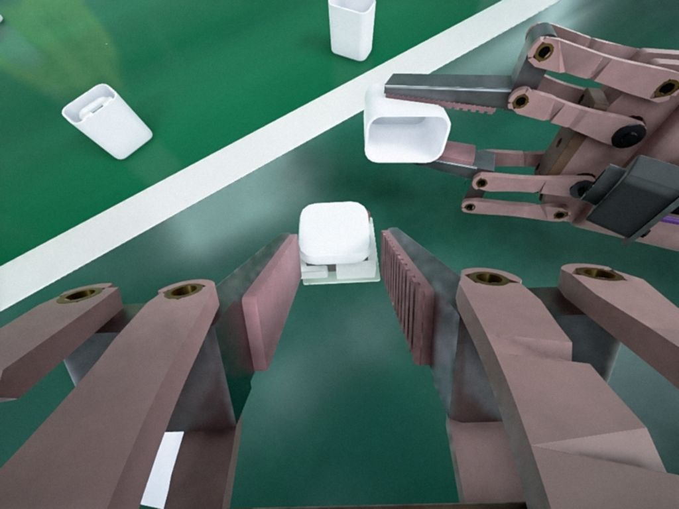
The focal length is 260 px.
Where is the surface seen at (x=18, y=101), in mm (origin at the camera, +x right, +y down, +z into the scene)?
(-354, -169, 291)

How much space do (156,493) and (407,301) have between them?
0.210 m

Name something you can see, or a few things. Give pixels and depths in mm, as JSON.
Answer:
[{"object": "white plastic shell", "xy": [392, 122], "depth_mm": 179}, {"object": "small white block", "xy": [343, 242], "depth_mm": 109}]

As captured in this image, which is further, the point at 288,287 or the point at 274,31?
the point at 274,31

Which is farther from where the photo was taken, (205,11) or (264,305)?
(205,11)

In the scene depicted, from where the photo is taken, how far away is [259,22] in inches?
12.61

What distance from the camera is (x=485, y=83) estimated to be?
0.130 metres

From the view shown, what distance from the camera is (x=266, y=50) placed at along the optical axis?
30.5 centimetres

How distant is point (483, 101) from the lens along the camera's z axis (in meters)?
0.130

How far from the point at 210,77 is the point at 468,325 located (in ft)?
1.200

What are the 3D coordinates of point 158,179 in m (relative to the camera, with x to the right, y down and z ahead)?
(-0.172, -0.071, 0.251)

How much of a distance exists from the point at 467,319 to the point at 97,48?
0.487 metres

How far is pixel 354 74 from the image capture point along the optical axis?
0.288 meters

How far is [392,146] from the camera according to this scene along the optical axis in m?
0.162

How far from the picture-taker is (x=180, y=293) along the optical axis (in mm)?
47

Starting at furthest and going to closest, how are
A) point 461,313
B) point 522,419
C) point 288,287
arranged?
point 288,287 > point 461,313 > point 522,419

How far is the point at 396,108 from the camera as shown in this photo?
13.7 centimetres

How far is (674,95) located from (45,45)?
566 millimetres
